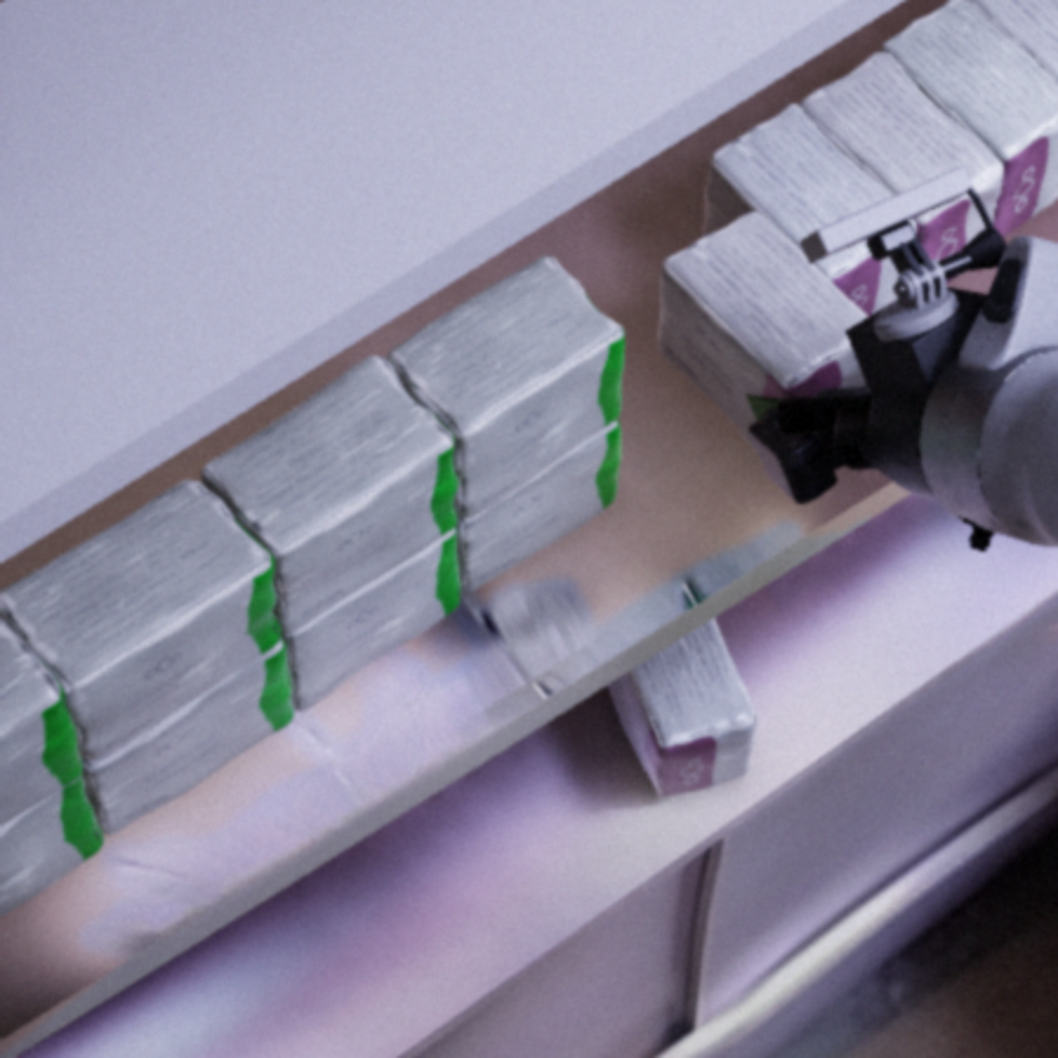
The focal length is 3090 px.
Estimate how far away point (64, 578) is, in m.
1.33
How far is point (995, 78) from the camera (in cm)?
160.7
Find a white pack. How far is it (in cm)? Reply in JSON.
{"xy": [517, 401], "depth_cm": 140.2}
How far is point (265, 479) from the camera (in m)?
1.37
